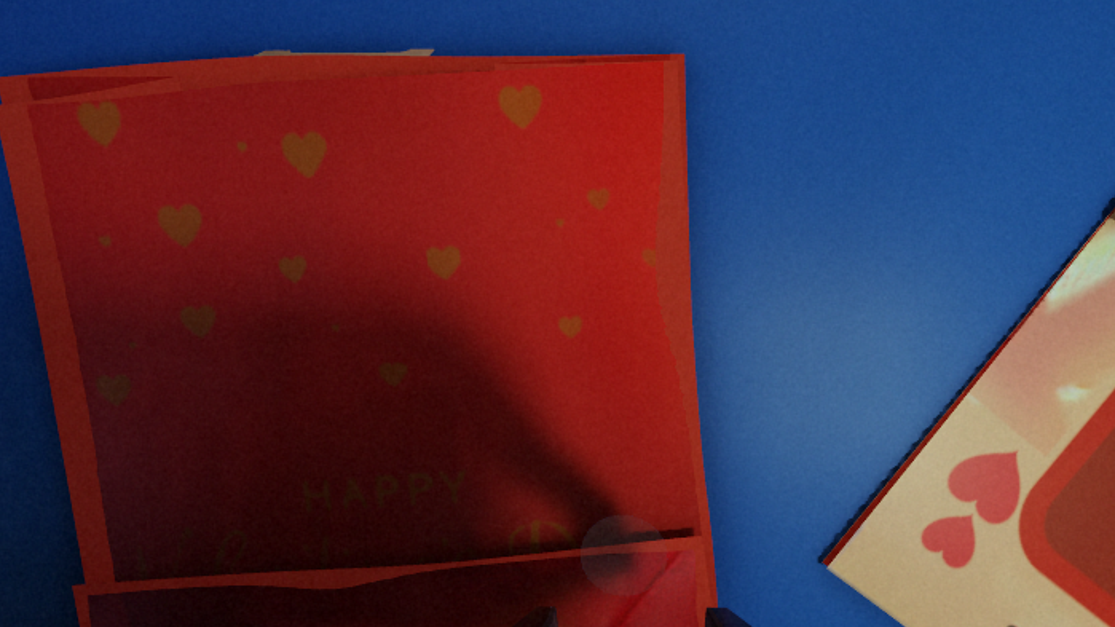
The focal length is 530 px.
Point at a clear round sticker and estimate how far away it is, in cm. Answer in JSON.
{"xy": [645, 536], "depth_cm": 14.3}
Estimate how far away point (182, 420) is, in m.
0.150
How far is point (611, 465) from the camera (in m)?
0.150
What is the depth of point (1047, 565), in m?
0.166
